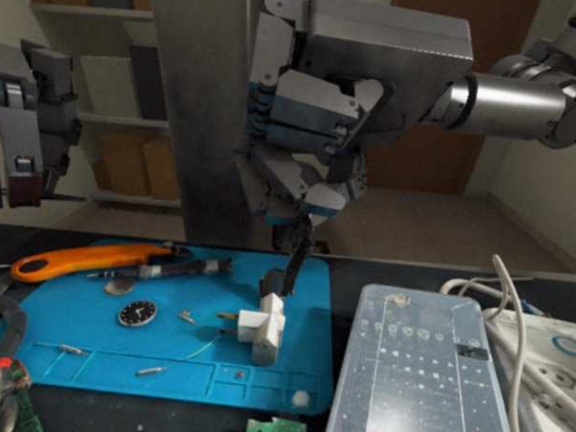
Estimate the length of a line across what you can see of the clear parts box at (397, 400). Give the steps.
Actual size ≈ 9.4 cm
Edge pixels: (333, 400), (502, 400)
Size in pixels = 502 - 333 = 169 px
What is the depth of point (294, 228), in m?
0.29
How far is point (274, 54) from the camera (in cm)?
18.8
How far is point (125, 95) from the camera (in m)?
1.66
